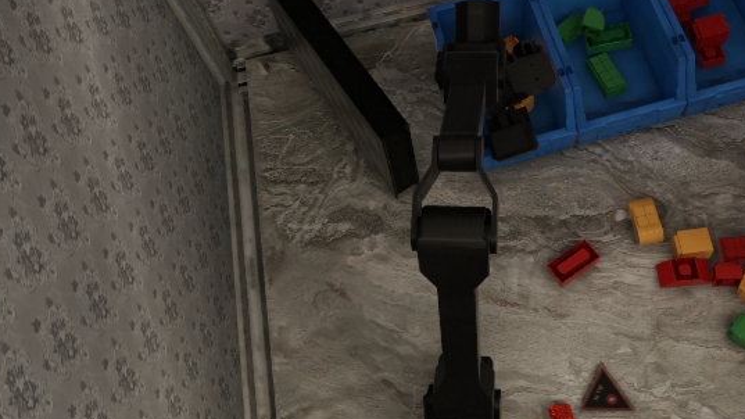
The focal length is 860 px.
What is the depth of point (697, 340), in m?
1.091
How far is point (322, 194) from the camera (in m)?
1.299
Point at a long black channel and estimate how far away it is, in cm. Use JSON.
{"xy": [287, 0], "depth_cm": 125.2}
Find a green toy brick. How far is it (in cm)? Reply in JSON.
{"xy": [744, 332], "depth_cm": 105.1}
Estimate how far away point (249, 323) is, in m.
1.292
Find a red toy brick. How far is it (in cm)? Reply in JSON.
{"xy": [695, 267], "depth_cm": 111.2}
